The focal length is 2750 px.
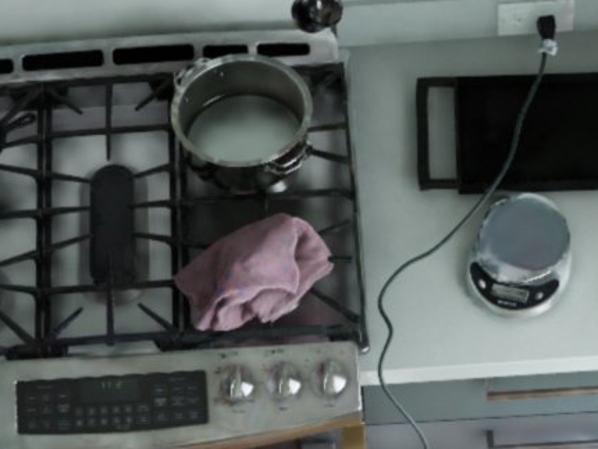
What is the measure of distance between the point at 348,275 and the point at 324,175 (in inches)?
8.86

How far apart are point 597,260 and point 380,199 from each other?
35.8 cm

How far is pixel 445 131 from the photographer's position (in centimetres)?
447.0

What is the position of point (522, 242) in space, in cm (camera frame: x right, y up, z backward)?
(34.5, -2.8, -429.1)

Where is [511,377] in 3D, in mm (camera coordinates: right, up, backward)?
(328, -236, -4296)

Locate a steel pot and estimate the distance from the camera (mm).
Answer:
(237, 141), 4414 mm

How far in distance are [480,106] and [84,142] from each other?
0.65 m

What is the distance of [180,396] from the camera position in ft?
13.78

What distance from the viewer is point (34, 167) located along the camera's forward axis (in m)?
4.51

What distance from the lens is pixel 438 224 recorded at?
4.37 metres

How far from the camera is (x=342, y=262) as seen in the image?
4285mm

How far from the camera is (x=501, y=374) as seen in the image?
424.2 centimetres

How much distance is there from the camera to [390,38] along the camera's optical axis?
4.57 metres

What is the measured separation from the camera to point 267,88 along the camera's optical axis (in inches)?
175.21
